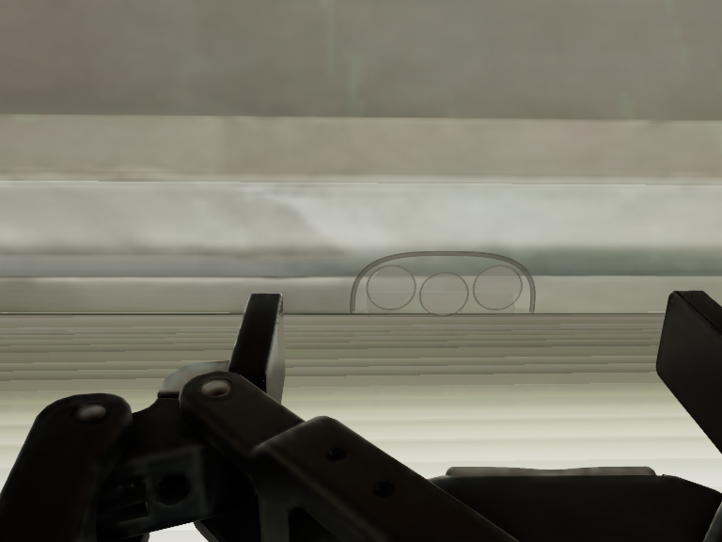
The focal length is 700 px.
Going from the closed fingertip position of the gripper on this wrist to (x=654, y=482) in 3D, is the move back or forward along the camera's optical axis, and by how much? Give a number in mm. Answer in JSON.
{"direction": "back", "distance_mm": 76}

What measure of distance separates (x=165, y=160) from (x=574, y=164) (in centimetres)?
11.9

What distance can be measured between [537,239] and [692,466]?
0.078 m

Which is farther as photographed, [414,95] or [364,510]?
[414,95]

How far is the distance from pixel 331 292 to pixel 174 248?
0.177ft

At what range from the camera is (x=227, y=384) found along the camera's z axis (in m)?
0.114

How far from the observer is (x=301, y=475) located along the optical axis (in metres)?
0.087

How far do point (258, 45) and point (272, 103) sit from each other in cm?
3.3

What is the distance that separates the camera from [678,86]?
0.932 feet

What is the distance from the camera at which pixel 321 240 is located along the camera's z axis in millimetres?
221

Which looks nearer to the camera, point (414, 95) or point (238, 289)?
point (238, 289)

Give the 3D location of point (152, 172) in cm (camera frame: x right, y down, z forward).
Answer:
(-5.9, -2.8, 19.7)

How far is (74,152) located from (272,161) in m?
0.057

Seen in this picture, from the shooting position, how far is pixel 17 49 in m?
0.279

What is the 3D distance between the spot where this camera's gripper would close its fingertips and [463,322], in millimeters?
39

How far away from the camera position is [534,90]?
0.280 metres

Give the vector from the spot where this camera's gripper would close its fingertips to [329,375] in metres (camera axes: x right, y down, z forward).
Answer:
(-0.034, 0.022, 0.032)

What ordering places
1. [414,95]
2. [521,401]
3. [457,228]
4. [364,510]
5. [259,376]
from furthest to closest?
[414,95] → [457,228] → [521,401] → [259,376] → [364,510]

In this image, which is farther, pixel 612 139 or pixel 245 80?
pixel 245 80

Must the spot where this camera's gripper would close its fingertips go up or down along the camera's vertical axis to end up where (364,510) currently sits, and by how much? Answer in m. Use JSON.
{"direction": "down", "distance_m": 0.019}

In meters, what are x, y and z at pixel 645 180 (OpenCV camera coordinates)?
(0.082, -0.026, 0.204)

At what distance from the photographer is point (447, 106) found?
0.273 m

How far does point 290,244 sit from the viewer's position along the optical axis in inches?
8.76

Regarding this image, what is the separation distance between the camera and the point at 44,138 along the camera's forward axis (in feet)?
0.663

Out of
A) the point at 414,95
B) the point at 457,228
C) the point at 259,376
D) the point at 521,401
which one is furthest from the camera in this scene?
the point at 414,95

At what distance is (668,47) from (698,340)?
0.195 meters

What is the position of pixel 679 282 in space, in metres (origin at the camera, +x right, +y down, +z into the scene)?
(0.098, 0.004, 0.219)
